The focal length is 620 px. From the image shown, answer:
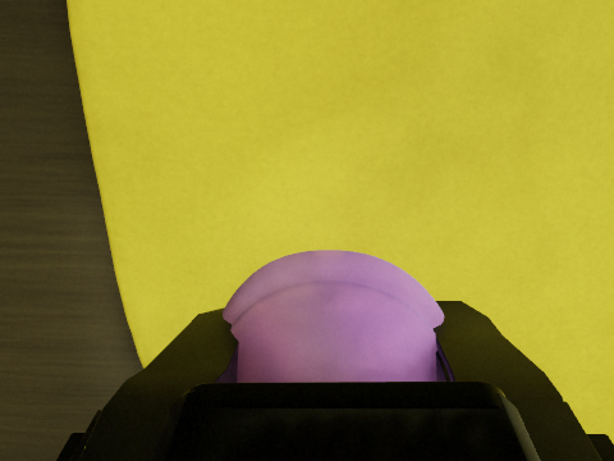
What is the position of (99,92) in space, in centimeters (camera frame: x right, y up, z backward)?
(-5.2, 3.4, -15.6)

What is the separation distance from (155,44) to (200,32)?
0.011 metres

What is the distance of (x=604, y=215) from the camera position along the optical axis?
162 mm

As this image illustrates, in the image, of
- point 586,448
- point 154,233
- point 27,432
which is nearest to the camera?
point 586,448

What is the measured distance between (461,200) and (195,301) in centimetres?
7.9

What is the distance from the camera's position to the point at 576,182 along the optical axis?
0.523ft

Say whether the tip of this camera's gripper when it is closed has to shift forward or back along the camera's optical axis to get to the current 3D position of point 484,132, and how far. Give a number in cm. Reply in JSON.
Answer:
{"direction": "forward", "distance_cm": 3.4}

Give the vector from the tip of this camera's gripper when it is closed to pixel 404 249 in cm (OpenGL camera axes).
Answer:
(2.1, 1.8, -4.6)

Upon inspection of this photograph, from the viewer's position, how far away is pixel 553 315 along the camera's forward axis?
173mm

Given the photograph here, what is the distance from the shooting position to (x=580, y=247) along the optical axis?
0.543ft

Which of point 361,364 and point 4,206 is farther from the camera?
point 4,206

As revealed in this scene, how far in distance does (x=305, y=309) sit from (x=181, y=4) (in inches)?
3.51

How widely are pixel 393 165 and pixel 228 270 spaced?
0.176 feet

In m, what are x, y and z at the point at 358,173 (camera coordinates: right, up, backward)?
(0.014, 0.015, -0.161)

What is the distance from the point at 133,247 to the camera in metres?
0.171

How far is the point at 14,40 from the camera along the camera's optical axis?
0.155 metres

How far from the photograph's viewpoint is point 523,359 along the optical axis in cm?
9.2

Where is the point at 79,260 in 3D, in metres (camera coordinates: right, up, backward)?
(-0.064, -0.008, -0.175)

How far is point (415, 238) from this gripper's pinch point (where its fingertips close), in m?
0.055

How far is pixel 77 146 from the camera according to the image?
164 millimetres

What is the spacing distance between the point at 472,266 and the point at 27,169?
123 mm

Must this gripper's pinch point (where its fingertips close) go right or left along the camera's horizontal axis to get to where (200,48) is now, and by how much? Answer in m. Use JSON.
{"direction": "left", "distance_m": 0.031}

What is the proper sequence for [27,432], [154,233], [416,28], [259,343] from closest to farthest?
[259,343]
[416,28]
[154,233]
[27,432]

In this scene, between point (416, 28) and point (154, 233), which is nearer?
point (416, 28)

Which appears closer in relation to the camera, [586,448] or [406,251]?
[586,448]

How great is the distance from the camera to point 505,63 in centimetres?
15.0
